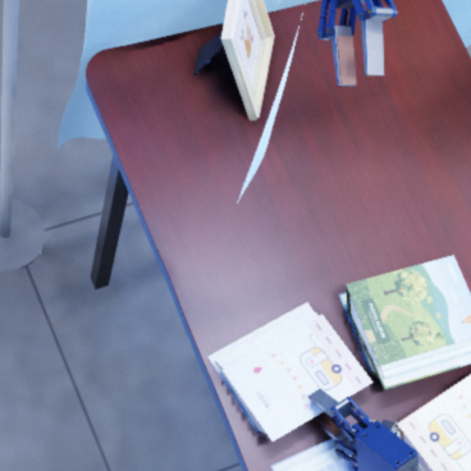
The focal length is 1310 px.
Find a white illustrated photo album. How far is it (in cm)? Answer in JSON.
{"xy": [259, 384], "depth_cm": 186.1}
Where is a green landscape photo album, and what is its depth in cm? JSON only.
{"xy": [428, 321], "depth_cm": 191.1}
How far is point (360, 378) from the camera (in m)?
1.89
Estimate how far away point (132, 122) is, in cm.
197.6
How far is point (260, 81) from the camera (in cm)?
202.2
